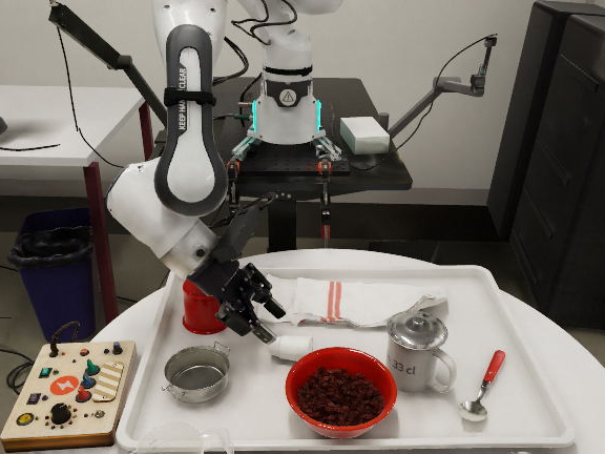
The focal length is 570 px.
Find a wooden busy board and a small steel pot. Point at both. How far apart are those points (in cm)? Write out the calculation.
Wooden busy board: pixel (82, 385), depth ≈ 85.7 cm
Small steel pot: pixel (191, 386), depth ≈ 89.5 cm
Offset across the image ≈ 15.7 cm
Depth offset = 89.5 - 85.7 = 3.8 cm
Total distance = √(offset across the image² + depth offset²) = √(15.7² + 3.8²) = 16.2 cm
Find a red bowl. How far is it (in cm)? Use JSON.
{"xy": [331, 357], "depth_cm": 89.5}
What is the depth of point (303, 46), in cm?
123.7
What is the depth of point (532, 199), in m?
2.44
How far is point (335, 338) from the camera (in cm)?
100.5
